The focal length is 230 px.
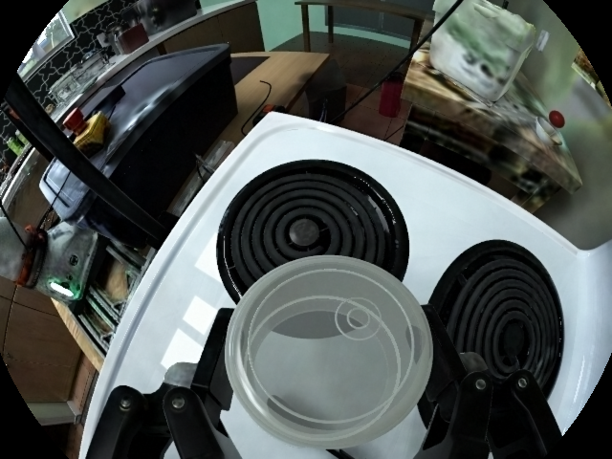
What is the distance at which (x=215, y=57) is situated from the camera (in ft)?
1.158

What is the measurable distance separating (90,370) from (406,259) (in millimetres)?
1912

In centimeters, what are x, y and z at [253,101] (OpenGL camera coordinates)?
(-15.1, 36.9, -57.4)

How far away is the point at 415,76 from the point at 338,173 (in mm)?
281

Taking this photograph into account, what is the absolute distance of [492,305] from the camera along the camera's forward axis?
0.163 meters

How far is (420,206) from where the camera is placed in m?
0.226

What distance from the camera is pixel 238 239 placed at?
0.209 m

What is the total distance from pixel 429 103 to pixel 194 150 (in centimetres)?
49.3

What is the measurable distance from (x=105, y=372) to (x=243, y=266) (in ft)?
0.723

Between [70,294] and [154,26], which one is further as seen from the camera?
[154,26]

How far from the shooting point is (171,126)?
35.1 cm

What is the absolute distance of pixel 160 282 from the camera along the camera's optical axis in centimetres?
20.2

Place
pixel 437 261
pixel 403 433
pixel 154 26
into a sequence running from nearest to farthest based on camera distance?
1. pixel 403 433
2. pixel 437 261
3. pixel 154 26

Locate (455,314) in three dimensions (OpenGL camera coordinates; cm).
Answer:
(13.6, -7.7, -16.5)

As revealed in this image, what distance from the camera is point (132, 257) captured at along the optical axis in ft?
1.167

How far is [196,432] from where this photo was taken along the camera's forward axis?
3.6 cm

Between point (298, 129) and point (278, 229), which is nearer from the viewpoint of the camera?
point (278, 229)
